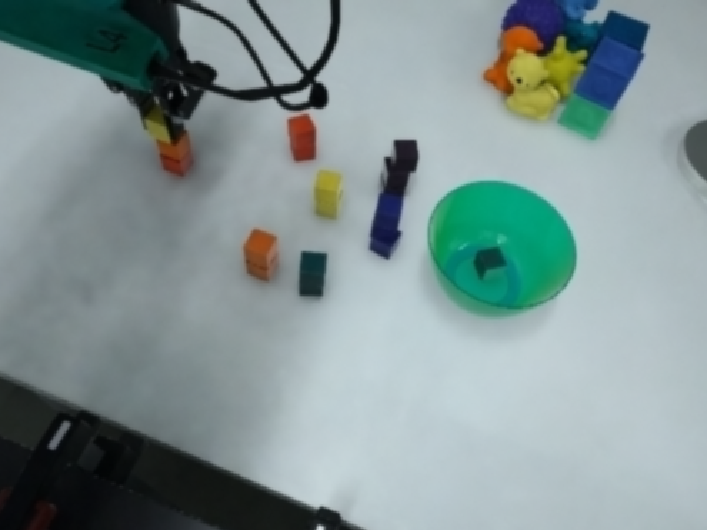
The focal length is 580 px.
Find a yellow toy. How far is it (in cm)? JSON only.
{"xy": [544, 105], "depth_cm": 75.8}
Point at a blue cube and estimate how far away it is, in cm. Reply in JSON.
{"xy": [620, 60], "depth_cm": 69.8}
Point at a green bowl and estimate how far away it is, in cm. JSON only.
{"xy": [547, 250], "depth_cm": 62.4}
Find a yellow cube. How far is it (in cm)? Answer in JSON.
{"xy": [159, 129], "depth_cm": 60.3}
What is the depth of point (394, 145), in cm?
63.0
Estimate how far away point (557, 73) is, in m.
0.768
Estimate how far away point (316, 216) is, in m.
0.667
